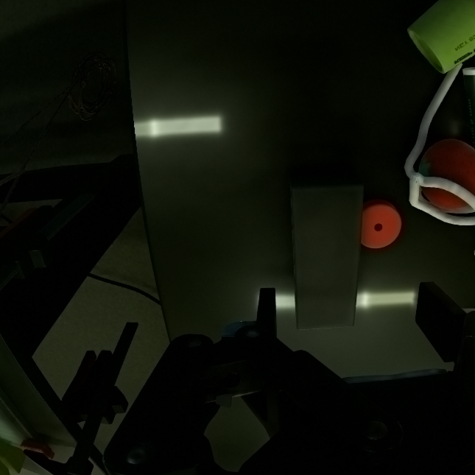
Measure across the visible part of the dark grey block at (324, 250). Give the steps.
Physical span ~ 4.7 cm
Endpoints: (293, 252), (360, 249)
Span in the image = sqrt((360 - 293)**2 + (252 - 249)**2) = 67 px
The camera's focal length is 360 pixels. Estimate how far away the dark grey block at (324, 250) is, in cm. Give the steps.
Depth = focal length * physical span / span in the image = 360 * 4.7 / 67 = 25.3 cm
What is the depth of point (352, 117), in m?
0.224
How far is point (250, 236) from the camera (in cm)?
26.8
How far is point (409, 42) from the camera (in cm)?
19.8
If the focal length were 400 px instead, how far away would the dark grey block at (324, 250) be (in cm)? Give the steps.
Depth = focal length * physical span / span in the image = 400 * 4.7 / 67 = 28.1 cm
